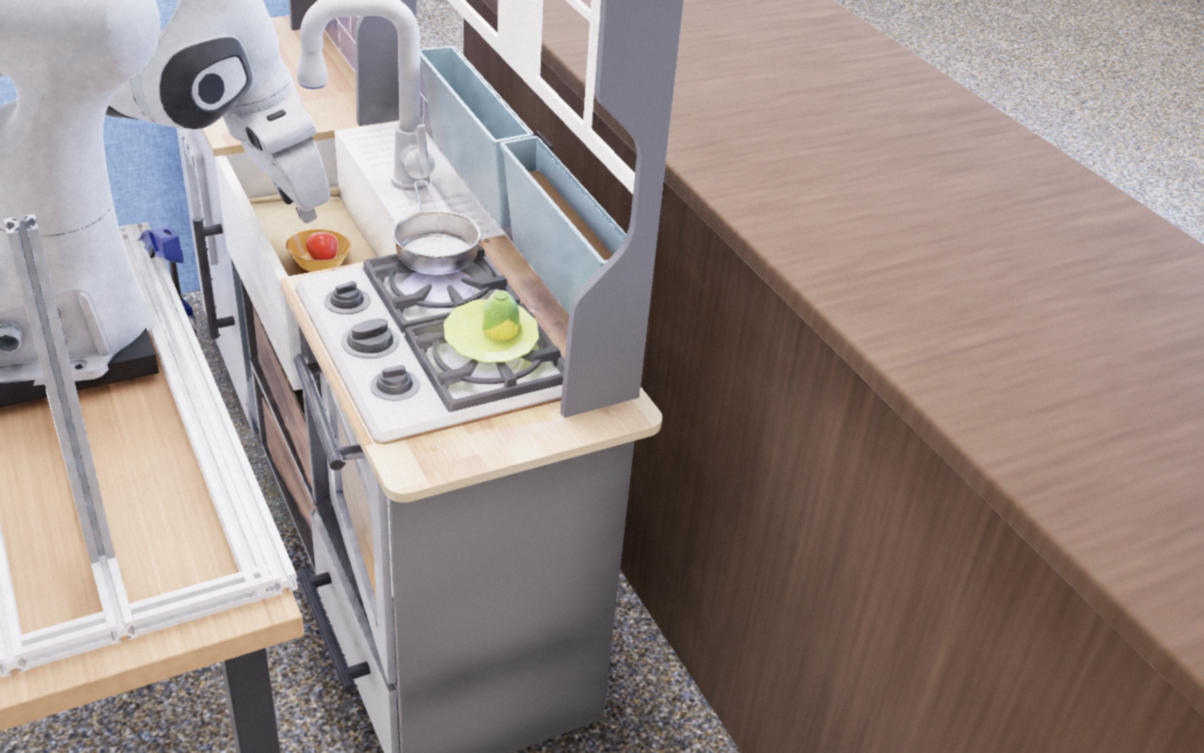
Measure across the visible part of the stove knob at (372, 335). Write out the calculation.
True span ≈ 4.7 cm
Edges: (348, 344), (391, 330)
Apparent span = √((391 - 348)² + (344 - 330)²) = 45 px
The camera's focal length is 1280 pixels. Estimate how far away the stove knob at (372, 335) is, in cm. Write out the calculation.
Depth = focal length · true span / apparent span = 1280 · 4.7 / 45 = 133.7 cm
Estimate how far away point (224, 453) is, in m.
1.17
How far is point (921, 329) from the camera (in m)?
1.18
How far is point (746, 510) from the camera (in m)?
1.45
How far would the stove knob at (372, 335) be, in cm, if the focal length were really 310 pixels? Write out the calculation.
Depth = focal length · true span / apparent span = 310 · 4.7 / 45 = 32.4 cm
